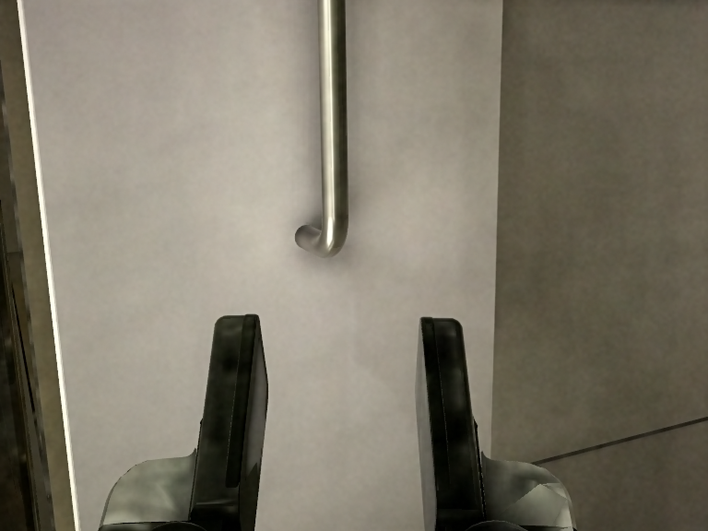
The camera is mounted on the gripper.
lens-to-surface at (535, 235) distance (centimeters): 38.9
the surface at (231, 10) distance from viewpoint (centimeters): 24.2
the surface at (295, 107) observed depth (centimeters): 25.6
